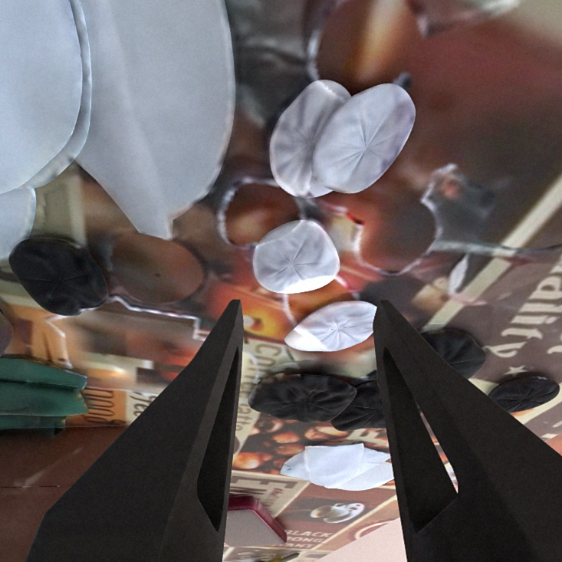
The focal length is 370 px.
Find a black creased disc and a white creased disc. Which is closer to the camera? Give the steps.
Black creased disc: pixel (271, 390), depth ≈ 21.0 cm
White creased disc: pixel (345, 162), depth ≈ 10.9 cm
Depths: 10.9 < 21.0
Answer: white creased disc
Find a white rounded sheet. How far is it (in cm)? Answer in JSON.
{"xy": [174, 82], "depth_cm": 10.2}
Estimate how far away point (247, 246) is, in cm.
14.6
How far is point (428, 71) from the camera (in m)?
0.103
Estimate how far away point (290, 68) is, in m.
0.102
